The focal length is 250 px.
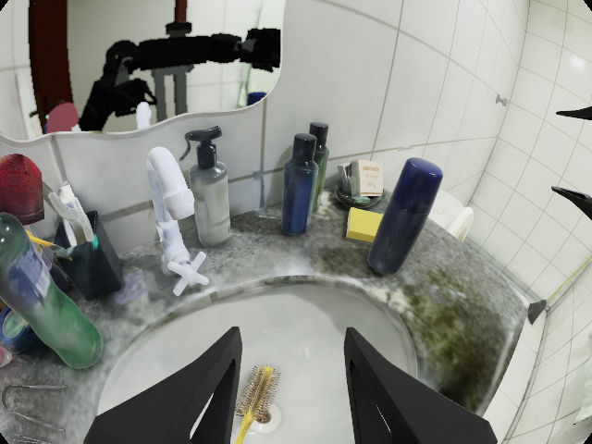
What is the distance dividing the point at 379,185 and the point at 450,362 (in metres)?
0.36

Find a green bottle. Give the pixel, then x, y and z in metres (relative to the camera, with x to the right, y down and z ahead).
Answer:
[84, 339], at (-0.217, 0.121, 0.171)

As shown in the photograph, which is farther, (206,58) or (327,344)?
(327,344)

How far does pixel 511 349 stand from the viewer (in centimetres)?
23.8

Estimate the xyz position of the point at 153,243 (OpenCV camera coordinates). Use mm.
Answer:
(-222, 34, 345)

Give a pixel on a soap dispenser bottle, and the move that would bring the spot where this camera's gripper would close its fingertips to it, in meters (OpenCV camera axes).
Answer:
[214, 200], offset (-0.102, -0.080, 0.198)

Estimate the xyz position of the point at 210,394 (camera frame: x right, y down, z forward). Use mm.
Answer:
(-27, 54, 62)

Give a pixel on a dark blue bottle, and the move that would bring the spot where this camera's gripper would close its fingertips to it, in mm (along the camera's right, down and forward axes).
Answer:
[403, 225], offset (134, -49, 183)

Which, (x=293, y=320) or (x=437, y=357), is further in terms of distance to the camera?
(x=293, y=320)

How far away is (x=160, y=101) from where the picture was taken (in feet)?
0.79

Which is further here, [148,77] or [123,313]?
[123,313]

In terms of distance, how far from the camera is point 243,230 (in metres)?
0.39

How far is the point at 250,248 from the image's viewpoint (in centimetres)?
36.4

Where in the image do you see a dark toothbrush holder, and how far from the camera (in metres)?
(102, 269), 0.235 metres

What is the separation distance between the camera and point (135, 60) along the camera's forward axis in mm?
195

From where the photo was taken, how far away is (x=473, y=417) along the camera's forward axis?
35 mm

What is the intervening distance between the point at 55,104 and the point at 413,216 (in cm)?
43.6

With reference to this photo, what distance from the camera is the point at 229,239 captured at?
1.203 feet

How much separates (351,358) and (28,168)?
0.25 meters

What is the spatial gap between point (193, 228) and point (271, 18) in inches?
13.22

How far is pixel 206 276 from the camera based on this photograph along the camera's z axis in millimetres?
313
